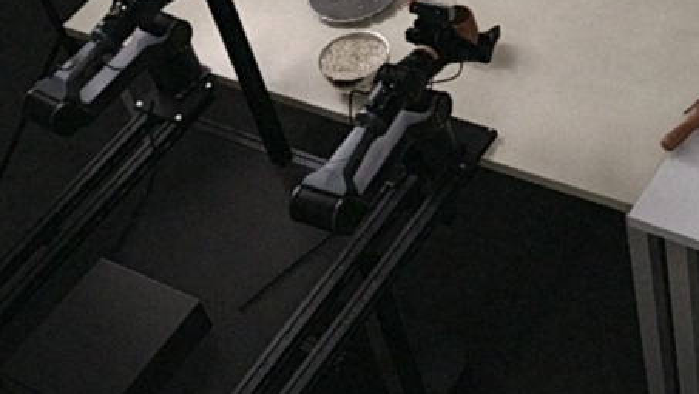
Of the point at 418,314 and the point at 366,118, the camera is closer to the point at 366,118.
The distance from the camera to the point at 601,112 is 2.31 metres.
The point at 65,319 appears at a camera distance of 2.23 metres.
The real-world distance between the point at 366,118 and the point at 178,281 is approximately 0.48 metres.
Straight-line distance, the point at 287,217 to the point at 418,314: 0.80 metres.
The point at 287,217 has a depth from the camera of 2.36 metres.
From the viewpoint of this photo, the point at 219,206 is 2.42 metres away.
